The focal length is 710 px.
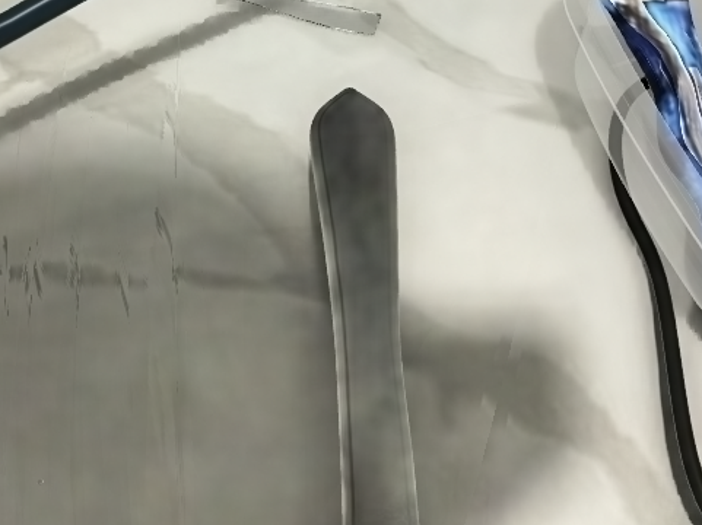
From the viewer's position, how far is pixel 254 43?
238mm

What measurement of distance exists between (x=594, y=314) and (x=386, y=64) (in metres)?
0.11

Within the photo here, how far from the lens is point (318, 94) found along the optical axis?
231 millimetres

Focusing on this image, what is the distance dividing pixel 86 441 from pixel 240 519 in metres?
0.04

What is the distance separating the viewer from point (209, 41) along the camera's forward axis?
0.774 ft

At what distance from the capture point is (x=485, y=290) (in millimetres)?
207

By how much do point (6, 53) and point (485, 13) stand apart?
0.582 feet

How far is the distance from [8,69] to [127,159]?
6.3 cm

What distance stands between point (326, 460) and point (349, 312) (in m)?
0.05

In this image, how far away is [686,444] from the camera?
0.596 feet

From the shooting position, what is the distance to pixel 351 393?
0.431ft

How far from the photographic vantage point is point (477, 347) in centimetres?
19.8

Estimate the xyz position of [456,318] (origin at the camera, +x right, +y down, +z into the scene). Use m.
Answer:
(0.030, 0.016, 0.201)

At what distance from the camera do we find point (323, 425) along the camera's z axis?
182mm

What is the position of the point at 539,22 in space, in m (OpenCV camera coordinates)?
(0.074, -0.095, 0.263)

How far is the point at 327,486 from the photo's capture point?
17.5 centimetres

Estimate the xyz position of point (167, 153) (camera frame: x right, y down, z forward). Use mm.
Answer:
(-56, -34, 213)

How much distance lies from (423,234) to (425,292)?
1.9 cm
